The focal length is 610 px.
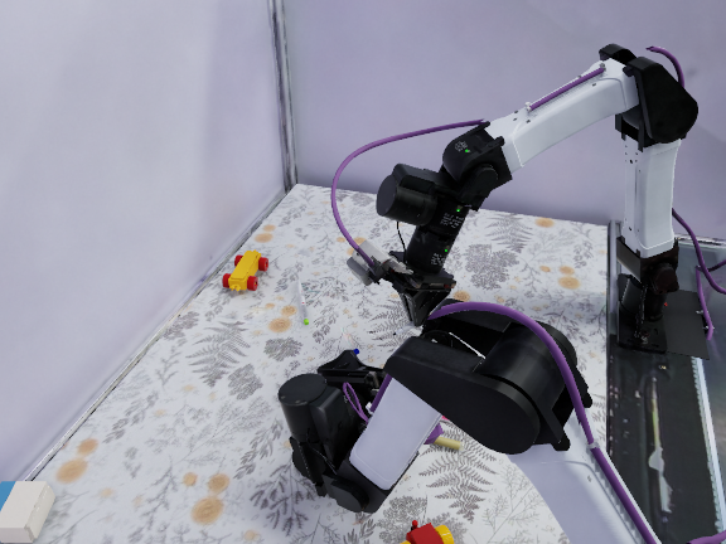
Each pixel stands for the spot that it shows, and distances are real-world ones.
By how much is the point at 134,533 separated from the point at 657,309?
848 mm

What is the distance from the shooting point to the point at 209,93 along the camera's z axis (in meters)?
1.100

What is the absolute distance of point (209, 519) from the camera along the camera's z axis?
28.96 inches

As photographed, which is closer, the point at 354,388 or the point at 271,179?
the point at 354,388

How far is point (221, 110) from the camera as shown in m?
1.148

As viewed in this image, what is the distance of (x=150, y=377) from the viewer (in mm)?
935

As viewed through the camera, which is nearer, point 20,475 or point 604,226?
point 20,475

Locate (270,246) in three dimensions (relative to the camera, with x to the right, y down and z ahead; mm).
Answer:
(-192, -53, 1244)

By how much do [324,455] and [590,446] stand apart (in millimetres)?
308

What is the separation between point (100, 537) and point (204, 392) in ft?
0.818

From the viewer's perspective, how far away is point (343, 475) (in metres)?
0.645

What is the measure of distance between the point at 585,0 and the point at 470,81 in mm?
246

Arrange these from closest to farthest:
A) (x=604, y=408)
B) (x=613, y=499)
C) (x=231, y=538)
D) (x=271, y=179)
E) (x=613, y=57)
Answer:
(x=613, y=499)
(x=231, y=538)
(x=613, y=57)
(x=604, y=408)
(x=271, y=179)

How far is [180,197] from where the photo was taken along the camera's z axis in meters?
1.067

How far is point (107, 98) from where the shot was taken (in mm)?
848

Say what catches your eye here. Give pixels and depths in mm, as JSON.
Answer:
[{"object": "yellow toy car", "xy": [237, 280], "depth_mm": 1097}]

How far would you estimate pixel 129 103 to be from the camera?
894 millimetres

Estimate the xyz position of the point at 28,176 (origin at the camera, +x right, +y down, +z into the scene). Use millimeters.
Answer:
(-419, -119, 737)
